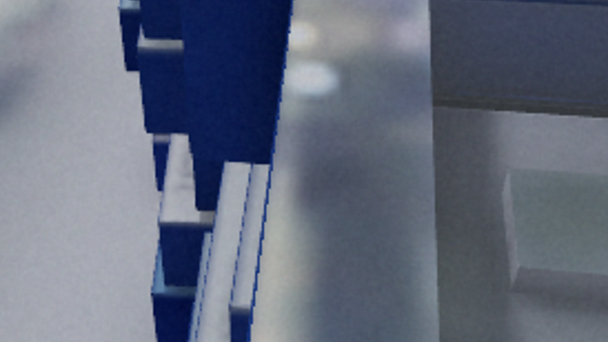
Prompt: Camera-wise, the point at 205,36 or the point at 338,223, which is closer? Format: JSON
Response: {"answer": "point at 338,223"}

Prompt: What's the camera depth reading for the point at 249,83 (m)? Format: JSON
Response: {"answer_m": 0.087}

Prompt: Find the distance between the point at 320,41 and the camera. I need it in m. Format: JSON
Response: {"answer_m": 0.073}

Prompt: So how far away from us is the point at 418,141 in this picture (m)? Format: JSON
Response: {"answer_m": 0.066}

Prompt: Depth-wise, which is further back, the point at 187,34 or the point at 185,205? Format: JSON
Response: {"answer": "point at 185,205"}

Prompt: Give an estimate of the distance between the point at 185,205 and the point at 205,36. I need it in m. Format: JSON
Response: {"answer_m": 0.123}

